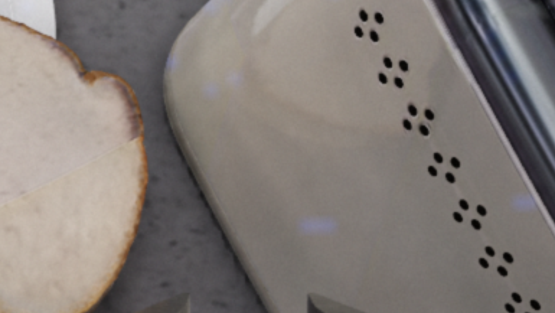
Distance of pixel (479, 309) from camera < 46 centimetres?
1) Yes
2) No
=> 1
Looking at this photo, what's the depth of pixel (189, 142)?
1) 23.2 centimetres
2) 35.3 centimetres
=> 2
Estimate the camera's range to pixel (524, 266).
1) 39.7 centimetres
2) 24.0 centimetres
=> 2
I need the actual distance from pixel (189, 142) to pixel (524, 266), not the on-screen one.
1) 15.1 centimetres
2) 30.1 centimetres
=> 1
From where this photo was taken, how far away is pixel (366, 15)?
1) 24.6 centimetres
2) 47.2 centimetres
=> 1
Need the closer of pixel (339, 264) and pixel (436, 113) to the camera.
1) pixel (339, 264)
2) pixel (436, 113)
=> 2
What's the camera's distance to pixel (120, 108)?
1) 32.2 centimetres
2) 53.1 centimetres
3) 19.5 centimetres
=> 1
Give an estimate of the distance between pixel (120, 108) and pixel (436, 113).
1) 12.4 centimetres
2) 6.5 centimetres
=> 1
